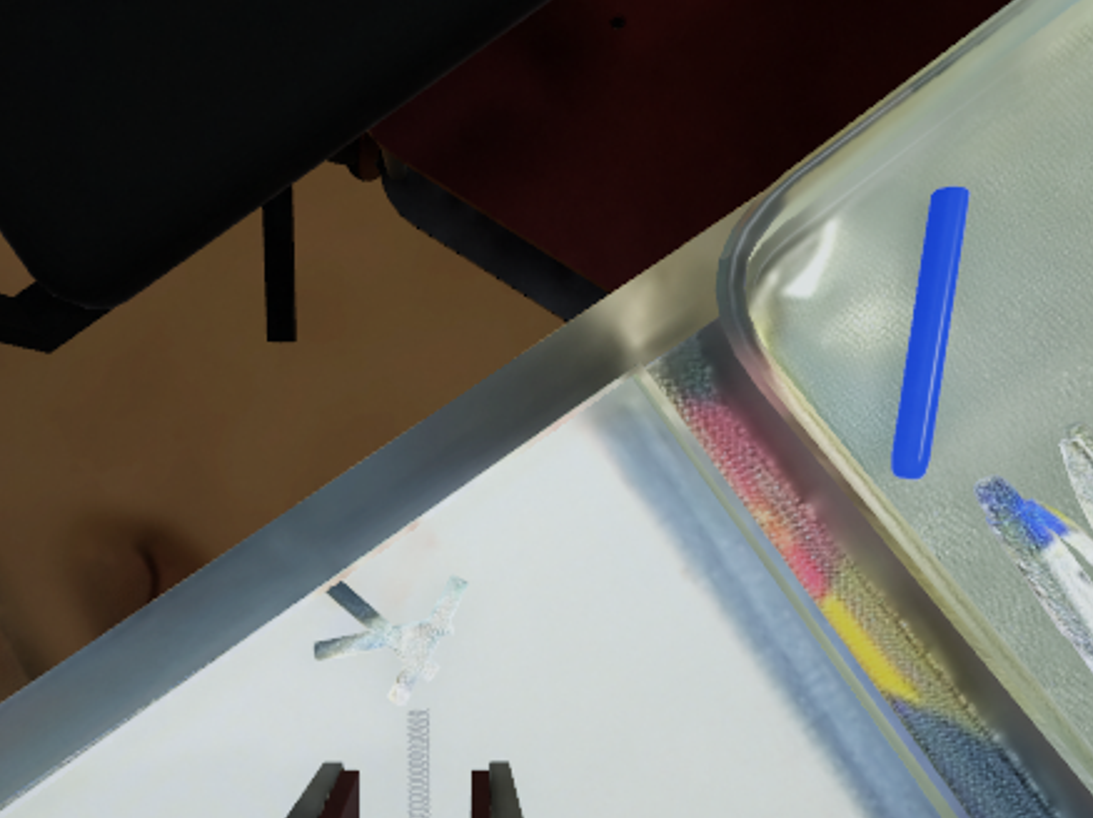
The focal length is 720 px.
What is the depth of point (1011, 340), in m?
0.144
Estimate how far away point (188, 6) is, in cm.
43.0
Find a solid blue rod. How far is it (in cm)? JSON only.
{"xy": [917, 412], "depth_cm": 13.7}
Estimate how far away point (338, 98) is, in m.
0.443
